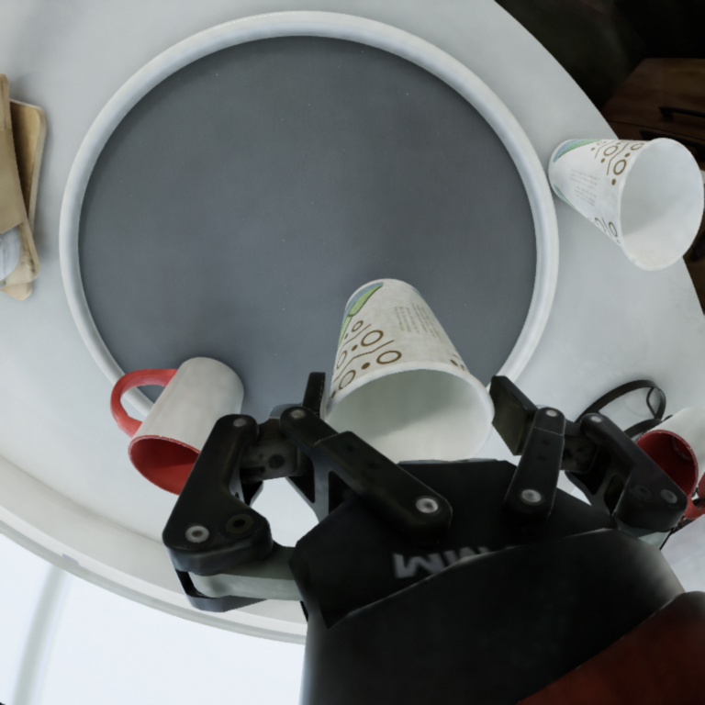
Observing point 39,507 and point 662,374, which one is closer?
point 662,374

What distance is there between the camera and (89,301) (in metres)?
0.285

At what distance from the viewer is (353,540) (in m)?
0.070

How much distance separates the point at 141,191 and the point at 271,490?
0.435m

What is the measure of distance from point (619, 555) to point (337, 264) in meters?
0.263

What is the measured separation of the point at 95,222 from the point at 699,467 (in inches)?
23.41

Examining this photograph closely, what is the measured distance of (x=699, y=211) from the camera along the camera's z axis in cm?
14.9

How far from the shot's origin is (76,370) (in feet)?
1.201

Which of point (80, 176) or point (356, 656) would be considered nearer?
point (356, 656)

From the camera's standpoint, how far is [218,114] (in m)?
0.201

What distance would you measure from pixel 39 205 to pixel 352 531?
0.402 meters

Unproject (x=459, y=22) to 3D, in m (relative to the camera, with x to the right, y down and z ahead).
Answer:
(0.079, -0.243, 0.177)

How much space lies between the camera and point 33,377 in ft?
1.229

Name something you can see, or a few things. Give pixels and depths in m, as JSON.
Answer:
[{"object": "paper cup", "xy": [616, 193], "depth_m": 0.155}, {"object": "black mug rack", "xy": [649, 423], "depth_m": 0.353}]

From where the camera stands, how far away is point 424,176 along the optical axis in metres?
0.233

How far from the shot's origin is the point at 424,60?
0.175m

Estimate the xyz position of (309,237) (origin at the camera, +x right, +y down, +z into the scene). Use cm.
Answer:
(-3.2, -8.7, 26.0)

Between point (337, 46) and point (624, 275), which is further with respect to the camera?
point (624, 275)
